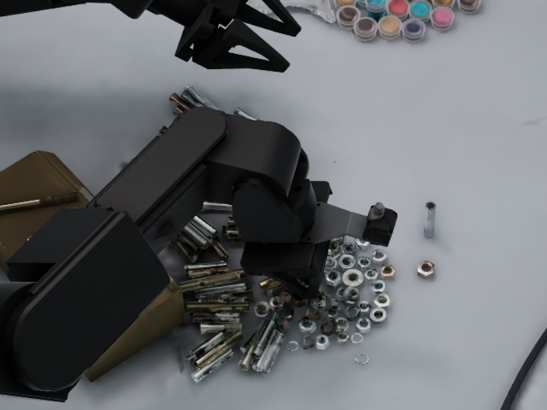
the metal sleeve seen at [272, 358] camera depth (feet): 7.3
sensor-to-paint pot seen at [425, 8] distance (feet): 8.1
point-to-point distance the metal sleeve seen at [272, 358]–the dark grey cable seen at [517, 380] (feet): 0.7
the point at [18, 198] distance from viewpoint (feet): 7.5
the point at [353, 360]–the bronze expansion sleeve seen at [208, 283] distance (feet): 0.5
